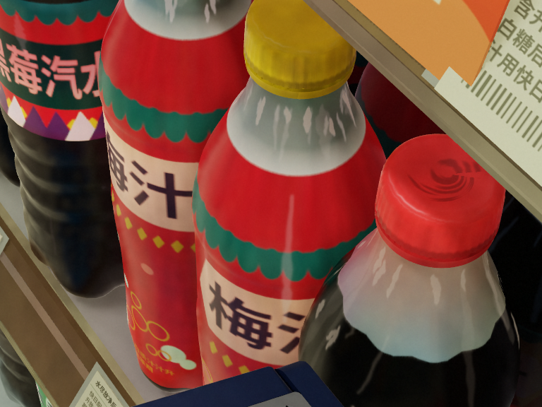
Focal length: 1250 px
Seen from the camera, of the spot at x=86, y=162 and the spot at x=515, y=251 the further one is the spot at x=86, y=162.
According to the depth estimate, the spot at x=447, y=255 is 11.2 in from the camera.
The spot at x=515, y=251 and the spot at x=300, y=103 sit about 2.9 in from each other.
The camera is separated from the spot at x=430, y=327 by 11.9 in.
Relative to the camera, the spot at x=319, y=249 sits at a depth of 13.8 in.
